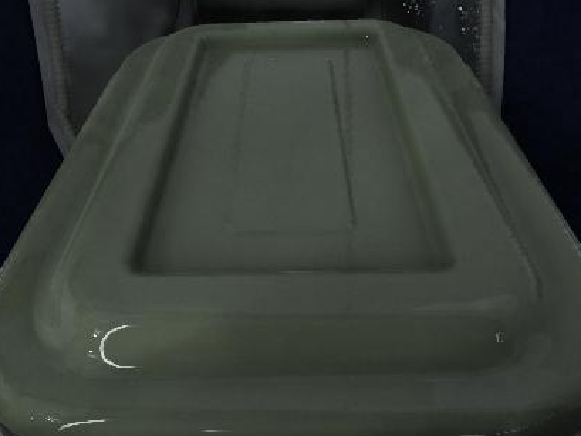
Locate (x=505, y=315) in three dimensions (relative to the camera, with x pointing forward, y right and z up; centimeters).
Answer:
(6.9, 2.9, -1.3)

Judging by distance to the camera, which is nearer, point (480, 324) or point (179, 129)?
point (480, 324)

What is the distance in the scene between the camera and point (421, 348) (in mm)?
68

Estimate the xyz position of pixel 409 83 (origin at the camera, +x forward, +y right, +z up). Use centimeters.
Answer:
(12.1, 2.8, 3.2)

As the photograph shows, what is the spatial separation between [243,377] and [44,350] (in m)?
0.029

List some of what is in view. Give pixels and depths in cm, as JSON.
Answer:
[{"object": "green lid", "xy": [202, 274], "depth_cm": 7.4}]

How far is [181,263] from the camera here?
0.080 meters

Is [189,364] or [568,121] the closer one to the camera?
[189,364]

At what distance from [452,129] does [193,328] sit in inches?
2.66

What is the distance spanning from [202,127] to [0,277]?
2.03 inches

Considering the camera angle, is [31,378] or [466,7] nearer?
[31,378]

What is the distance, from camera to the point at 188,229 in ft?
0.284

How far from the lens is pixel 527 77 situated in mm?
152

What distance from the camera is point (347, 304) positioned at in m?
0.069

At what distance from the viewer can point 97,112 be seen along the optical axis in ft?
0.409

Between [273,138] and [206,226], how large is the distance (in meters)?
0.030

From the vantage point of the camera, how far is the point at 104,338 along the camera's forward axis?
6.8cm

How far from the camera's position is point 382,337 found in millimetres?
68
